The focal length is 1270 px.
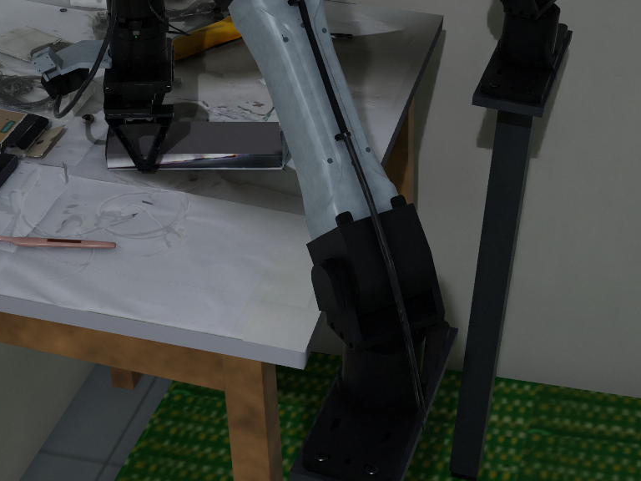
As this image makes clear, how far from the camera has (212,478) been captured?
74.41 inches

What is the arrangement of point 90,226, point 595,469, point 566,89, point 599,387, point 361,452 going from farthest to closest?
point 599,387 > point 595,469 > point 566,89 > point 90,226 > point 361,452

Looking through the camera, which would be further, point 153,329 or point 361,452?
point 153,329

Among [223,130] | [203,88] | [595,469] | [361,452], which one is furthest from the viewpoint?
[595,469]

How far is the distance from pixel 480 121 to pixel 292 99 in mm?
903

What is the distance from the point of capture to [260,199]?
1.270 metres

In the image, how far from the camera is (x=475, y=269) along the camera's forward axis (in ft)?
6.422

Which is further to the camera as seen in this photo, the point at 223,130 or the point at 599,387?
the point at 599,387

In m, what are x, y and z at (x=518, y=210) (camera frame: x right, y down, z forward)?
(0.249, -0.037, 1.595)

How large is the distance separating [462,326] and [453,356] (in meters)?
0.065

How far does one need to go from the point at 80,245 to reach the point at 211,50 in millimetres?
428

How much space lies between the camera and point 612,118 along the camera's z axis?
1.757 meters

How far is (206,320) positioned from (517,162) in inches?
22.88

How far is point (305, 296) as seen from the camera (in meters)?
1.143

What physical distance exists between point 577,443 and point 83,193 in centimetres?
97.7

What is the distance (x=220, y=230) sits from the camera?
122.1 cm

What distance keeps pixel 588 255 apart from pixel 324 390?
0.476 meters

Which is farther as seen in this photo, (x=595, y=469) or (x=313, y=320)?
(x=595, y=469)

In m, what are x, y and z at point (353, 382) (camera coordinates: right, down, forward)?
(0.025, 0.110, 0.979)

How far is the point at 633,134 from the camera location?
176.1cm

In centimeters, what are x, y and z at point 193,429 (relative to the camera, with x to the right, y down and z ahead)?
(-19.9, 29.6, 198.1)

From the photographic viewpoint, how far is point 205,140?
1.322m

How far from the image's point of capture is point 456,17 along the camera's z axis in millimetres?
1738
